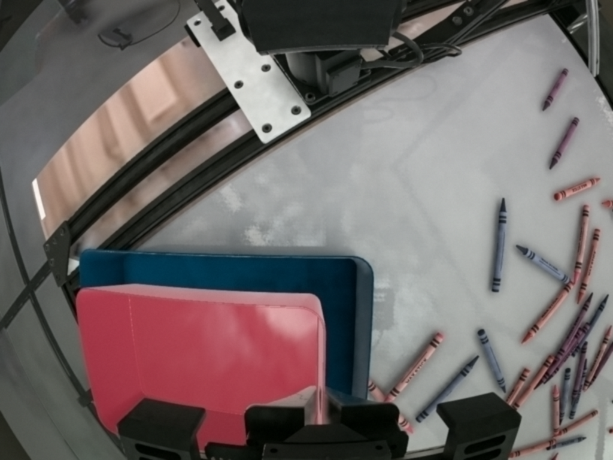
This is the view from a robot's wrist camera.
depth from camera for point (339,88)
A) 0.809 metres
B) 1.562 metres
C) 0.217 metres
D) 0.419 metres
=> C
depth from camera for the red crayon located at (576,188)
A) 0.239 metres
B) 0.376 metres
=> A
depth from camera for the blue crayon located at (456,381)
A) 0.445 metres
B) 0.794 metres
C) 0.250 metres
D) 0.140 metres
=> C
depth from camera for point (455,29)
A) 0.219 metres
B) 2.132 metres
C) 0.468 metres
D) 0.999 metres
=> A
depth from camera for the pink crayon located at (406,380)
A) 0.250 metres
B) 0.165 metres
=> A
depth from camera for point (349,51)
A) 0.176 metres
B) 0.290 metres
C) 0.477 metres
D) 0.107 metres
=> A
